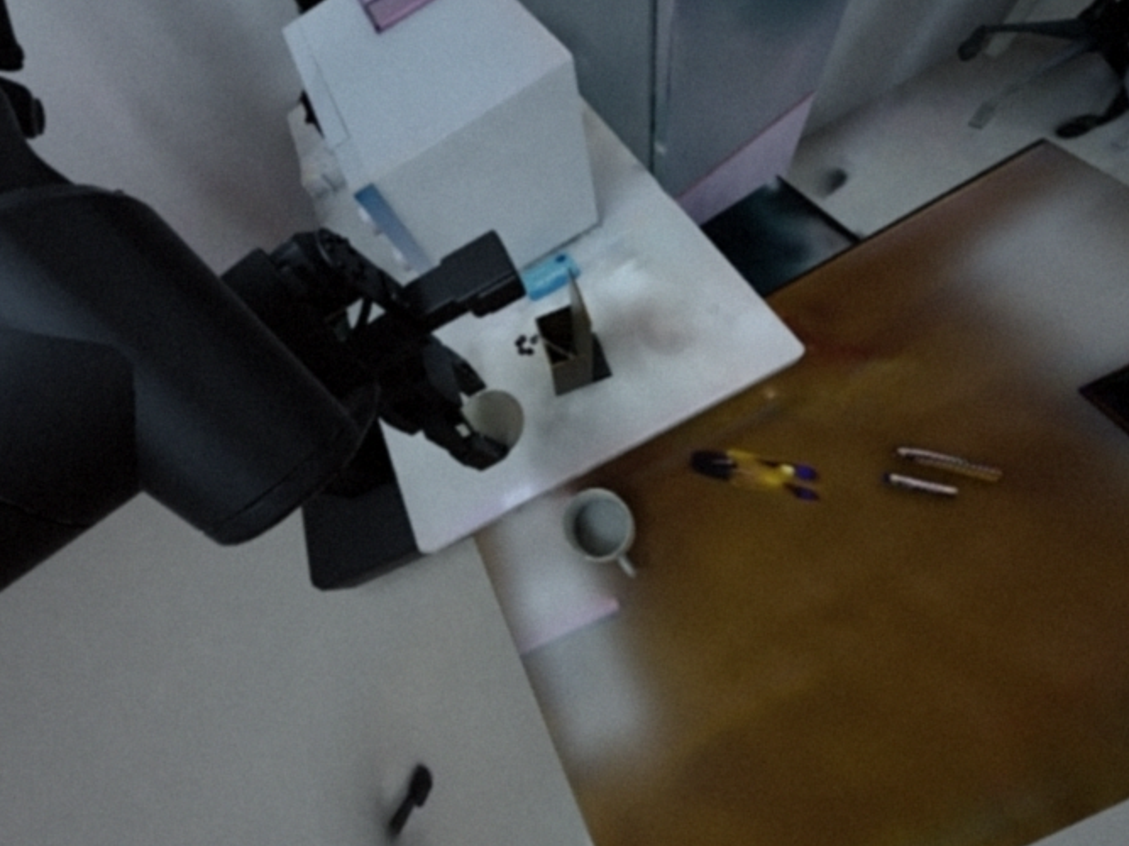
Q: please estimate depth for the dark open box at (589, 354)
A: The dark open box at (589, 354) appears at a camera distance of 51.4 cm.
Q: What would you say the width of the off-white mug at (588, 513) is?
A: For the off-white mug at (588, 513), the width is 8.8 cm.
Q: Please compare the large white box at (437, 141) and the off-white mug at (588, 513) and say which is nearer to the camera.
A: Of the large white box at (437, 141) and the off-white mug at (588, 513), the lower depth value goes to the large white box.
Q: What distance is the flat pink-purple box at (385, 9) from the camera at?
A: From where the picture was taken, the flat pink-purple box at (385, 9) is about 56.6 cm away.
